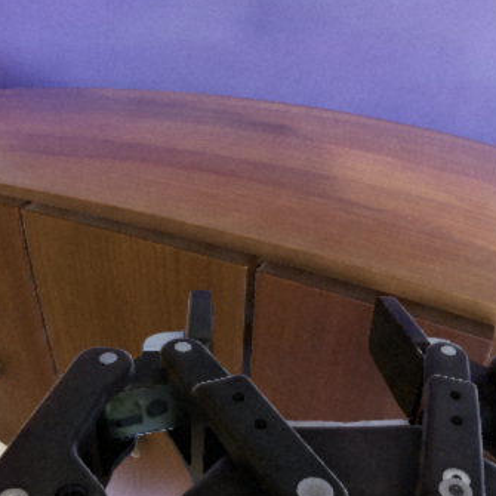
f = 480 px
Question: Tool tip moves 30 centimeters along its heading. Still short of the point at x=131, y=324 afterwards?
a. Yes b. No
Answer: b. No

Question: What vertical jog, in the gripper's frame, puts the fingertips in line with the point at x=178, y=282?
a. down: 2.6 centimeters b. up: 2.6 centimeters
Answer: a. down: 2.6 centimeters

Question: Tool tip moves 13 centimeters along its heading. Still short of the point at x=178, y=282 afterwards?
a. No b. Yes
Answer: a. No

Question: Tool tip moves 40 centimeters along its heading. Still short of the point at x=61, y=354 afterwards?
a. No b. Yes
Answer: a. No

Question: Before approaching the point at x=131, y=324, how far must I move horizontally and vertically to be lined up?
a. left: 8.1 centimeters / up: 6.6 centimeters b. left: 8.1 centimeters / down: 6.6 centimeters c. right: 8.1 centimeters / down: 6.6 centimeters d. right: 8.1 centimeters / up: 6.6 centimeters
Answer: b. left: 8.1 centimeters / down: 6.6 centimeters

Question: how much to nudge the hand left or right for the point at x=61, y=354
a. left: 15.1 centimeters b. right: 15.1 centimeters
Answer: a. left: 15.1 centimeters

